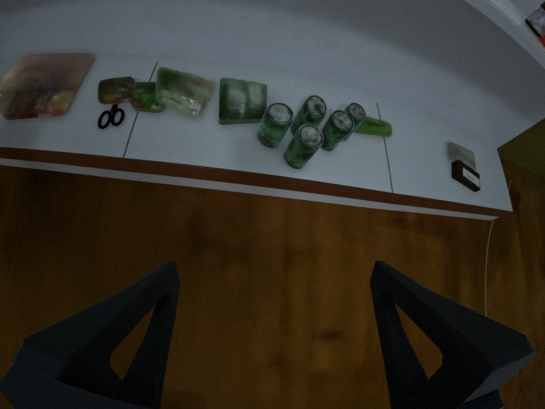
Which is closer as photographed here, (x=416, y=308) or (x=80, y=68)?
(x=416, y=308)

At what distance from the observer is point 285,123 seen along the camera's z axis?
57.9cm

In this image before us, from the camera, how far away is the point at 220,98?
648mm

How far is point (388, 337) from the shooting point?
0.318ft

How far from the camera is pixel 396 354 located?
0.092m

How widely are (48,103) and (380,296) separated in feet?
2.777

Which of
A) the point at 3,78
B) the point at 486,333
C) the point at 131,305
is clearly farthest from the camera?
the point at 3,78

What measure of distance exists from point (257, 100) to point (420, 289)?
0.658 meters

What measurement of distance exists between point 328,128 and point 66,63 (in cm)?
78.4

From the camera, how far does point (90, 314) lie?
2.54 inches

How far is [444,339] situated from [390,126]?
2.784 feet

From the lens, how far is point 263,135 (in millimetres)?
633

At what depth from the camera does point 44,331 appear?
0.051m

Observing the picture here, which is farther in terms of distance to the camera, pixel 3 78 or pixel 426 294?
pixel 3 78

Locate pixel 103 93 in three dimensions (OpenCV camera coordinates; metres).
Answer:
(-0.425, -0.279, 0.568)

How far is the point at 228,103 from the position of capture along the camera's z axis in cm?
64.2

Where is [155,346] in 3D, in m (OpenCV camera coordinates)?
(-0.047, 0.057, 0.094)
